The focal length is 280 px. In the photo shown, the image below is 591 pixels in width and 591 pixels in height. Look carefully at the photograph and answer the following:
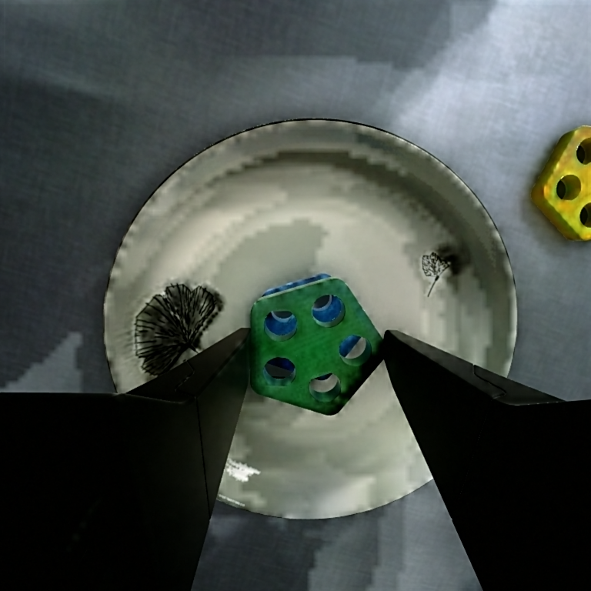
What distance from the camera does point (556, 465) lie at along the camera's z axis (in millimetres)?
46

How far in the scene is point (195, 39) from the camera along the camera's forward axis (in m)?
0.13

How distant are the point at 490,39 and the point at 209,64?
0.438 ft

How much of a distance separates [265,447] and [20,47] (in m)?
0.22

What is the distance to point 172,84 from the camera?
0.13 meters

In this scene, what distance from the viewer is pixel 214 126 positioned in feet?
0.45

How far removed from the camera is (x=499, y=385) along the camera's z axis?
0.211 feet

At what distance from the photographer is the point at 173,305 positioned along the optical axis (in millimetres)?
137

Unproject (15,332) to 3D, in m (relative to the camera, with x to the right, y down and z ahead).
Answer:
(-0.148, 0.019, 0.150)

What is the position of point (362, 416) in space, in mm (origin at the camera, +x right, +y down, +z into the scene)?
(36, 65, 153)

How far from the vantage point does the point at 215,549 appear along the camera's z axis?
0.17m

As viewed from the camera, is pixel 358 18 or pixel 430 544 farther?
pixel 430 544

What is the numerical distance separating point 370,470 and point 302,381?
77mm

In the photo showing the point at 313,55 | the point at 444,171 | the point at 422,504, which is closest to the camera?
the point at 444,171

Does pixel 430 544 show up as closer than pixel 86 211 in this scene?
No

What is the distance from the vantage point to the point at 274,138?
11.3 cm

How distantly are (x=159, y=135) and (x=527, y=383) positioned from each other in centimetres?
23.7
